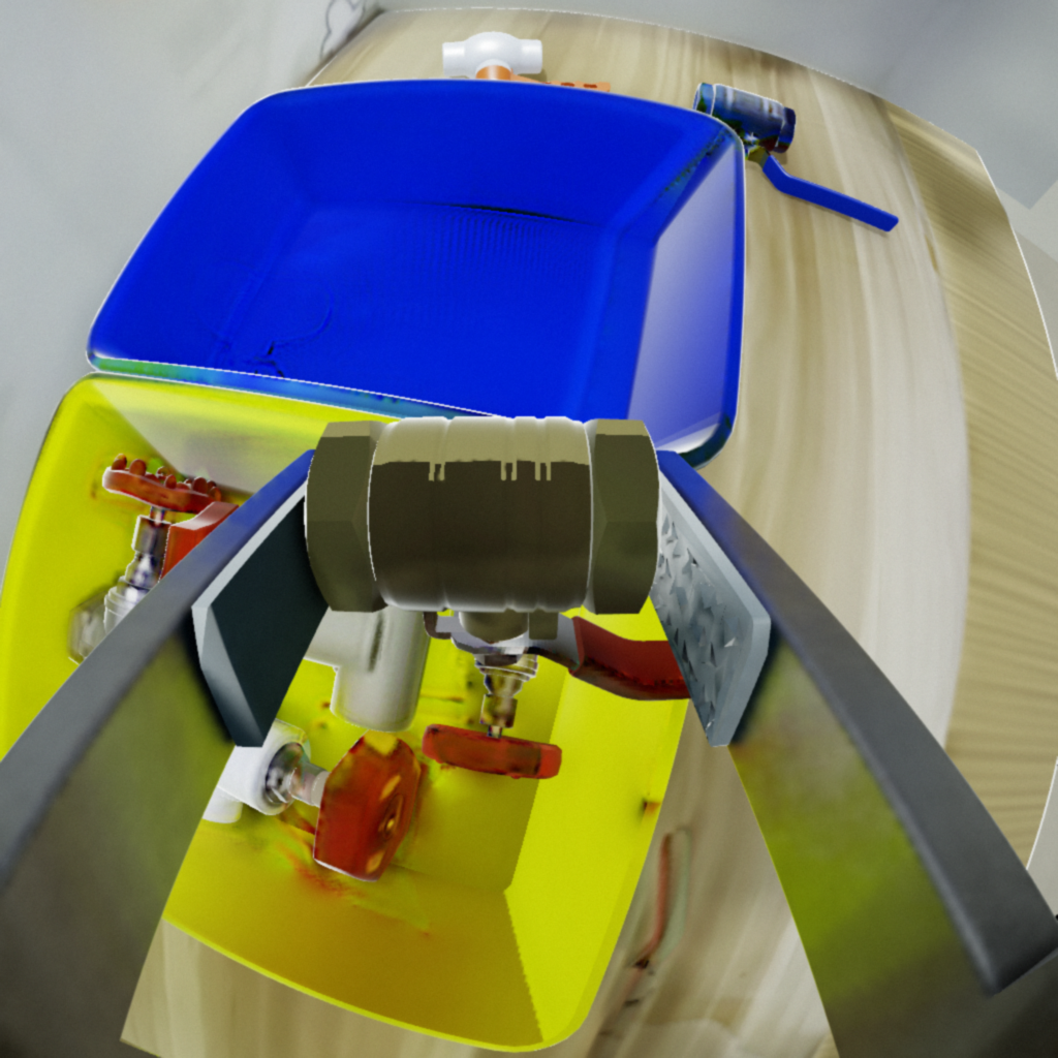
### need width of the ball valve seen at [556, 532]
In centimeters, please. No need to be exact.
~5 cm

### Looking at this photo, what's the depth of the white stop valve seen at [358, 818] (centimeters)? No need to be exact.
~14 cm

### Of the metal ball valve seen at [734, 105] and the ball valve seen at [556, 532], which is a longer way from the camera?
The metal ball valve

